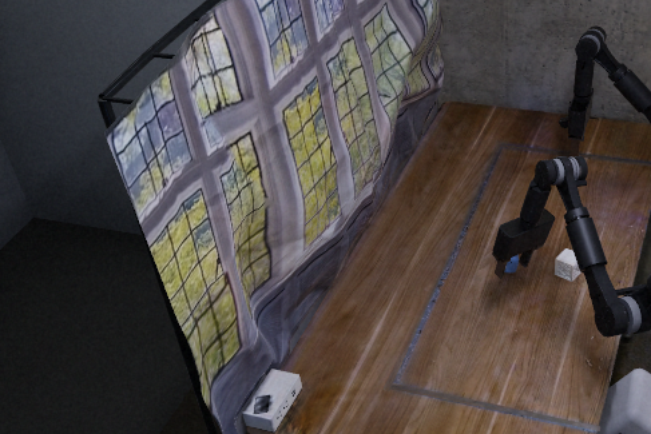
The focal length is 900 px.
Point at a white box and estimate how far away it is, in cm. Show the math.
Pixel: (274, 403)
Opposite edges: (254, 428), (289, 372)
Span in the image = √((289 − 254)² + (428 − 372)²) = 66 px
True span ≈ 14.7 cm
Distance from the camera = focal length × true span ÷ span in the image = 900 × 14.7 ÷ 66 = 200.5 cm
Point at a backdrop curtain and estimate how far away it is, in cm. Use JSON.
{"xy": [342, 14], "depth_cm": 208.0}
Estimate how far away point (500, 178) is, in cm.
263.6
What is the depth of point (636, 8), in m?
2.600
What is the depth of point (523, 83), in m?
2.871
